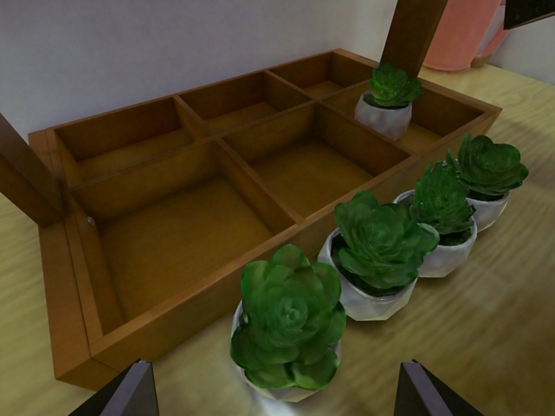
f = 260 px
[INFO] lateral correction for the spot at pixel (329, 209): Right
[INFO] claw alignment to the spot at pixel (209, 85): Left 3.4 inches; up 6.4 inches
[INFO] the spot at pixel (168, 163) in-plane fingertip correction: Left 3.9 inches; up 2.9 inches
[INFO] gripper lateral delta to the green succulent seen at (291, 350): Right 0.3 inches
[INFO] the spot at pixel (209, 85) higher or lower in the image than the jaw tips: Higher
